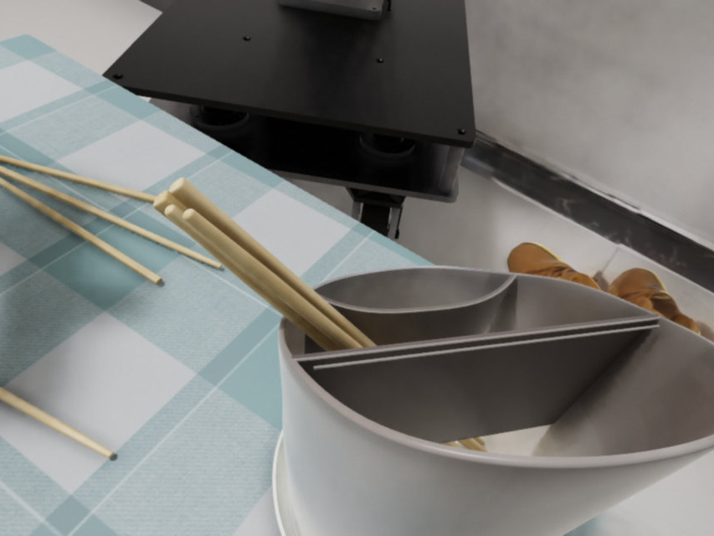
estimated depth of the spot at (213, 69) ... 0.665 m
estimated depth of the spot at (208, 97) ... 0.619 m
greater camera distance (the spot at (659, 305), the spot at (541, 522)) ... The spot at (659, 305)
